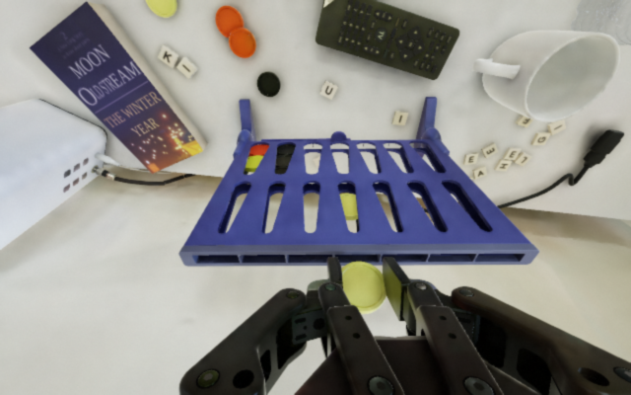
### Is the separation between the black remote control at (364, 30) and the camera under 9 in?
no

### Which is the more distant of the white mug at (545, 58) and the black power cord at (597, 147)?
the black power cord

### What is the depth value of the letter tile at (168, 53)? No need to be exact.
~12 in

